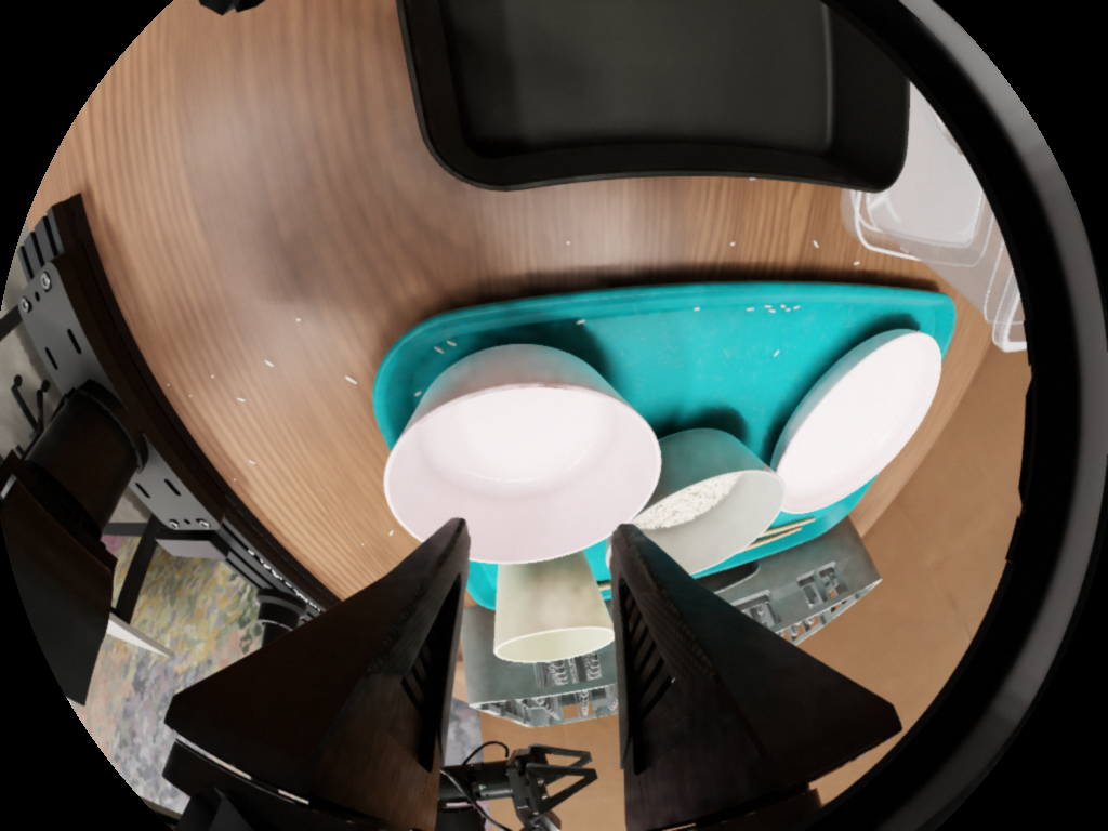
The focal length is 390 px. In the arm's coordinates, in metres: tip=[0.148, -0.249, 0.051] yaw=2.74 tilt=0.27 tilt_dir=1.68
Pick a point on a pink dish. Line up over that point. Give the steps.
Pink dish: pixel (526, 449)
Going straight down, the gripper lands at: (510, 354)
Gap right in the picture ≈ 0.008 m
Gap up in the picture ≈ -0.061 m
Picture right, in the arm's axes = (cos(yaw), sin(yaw)) = (cos(2.74), sin(2.74)) = (-0.920, 0.391)
Picture up, in the arm's axes = (-sin(yaw), cos(yaw)) = (-0.391, -0.920)
Move = gap right × picture right + gap up × picture up = 0.008 × (-0.920, 0.391) + (-0.061) × (-0.391, -0.920) = (0.016, 0.059) m
Goal = tip + move = (0.148, -0.249) + (0.016, 0.059) = (0.164, -0.190) m
Distance to move = √(0.016² + 0.059²) = 0.061 m
Lined up to begin with (within 0.02 m)? 0.061 ≥ 0.02, so no
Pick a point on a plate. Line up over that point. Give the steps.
Plate: pixel (894, 371)
Going straight down, the gripper lands at: (510, 354)
Gap right in the picture ≈ 0.288 m
Gap up in the picture ≈ -0.007 m
Picture right, in the arm's axes = (cos(yaw), sin(yaw)) = (cos(2.74), sin(2.74)) = (-0.920, 0.391)
Picture up, in the arm's axes = (-sin(yaw), cos(yaw)) = (-0.391, -0.920)
Move = gap right × picture right + gap up × picture up = 0.288 × (-0.920, 0.391) + (-0.007) × (-0.391, -0.920) = (-0.262, 0.119) m
Goal = tip + move = (0.148, -0.249) + (-0.262, 0.119) = (-0.114, -0.130) m
Distance to move = √((-0.262)² + 0.119²) = 0.288 m
Lined up to begin with (within 0.02 m)? 0.288 ≥ 0.02, so no
